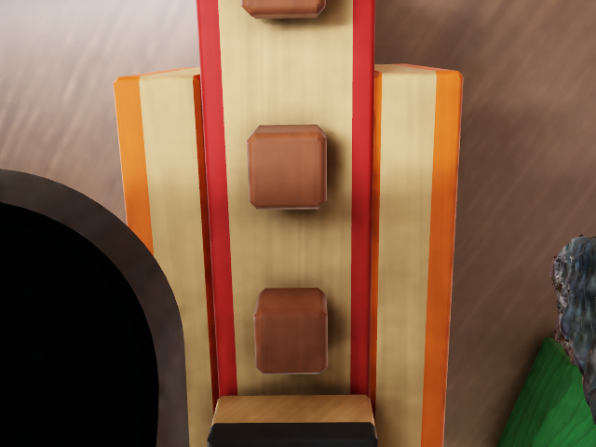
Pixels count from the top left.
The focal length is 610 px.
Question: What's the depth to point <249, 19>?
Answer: The camera is separated from point <249, 19> by 10.7 centimeters.

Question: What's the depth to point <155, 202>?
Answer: The camera is separated from point <155, 202> by 11.7 centimeters.

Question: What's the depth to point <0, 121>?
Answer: The camera is separated from point <0, 121> by 20.9 centimeters.

